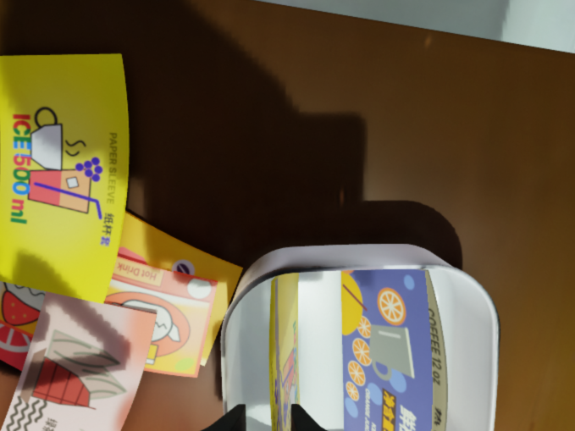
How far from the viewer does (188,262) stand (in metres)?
0.259

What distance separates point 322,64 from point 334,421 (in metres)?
0.191

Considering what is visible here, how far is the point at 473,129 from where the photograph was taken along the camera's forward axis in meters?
0.254

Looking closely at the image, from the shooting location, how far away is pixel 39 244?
0.248 metres

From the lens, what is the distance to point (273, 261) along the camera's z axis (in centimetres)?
23.4

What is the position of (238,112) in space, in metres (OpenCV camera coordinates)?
(-0.024, -0.051, 0.248)

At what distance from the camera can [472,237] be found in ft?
0.872

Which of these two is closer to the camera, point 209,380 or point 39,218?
point 39,218

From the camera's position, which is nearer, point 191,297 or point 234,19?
point 234,19

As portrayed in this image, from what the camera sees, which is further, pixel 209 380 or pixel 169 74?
pixel 209 380

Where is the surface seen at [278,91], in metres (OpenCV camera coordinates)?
(-0.005, -0.061, 0.247)

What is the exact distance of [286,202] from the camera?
0.258 metres

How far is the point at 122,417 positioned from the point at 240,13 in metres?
0.217

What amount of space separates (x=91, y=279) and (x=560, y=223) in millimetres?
243

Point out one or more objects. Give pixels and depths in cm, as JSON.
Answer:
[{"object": "orange printed paper", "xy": [179, 328], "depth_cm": 26.4}, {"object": "golden yellow card", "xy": [148, 252], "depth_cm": 25.7}, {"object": "pale pink illustrated card", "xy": [47, 414], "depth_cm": 27.0}, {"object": "yellow printed paper", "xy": [39, 171], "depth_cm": 24.2}]

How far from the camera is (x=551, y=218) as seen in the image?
0.265m

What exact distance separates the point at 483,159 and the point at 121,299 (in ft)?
0.649

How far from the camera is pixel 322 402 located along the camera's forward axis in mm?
279
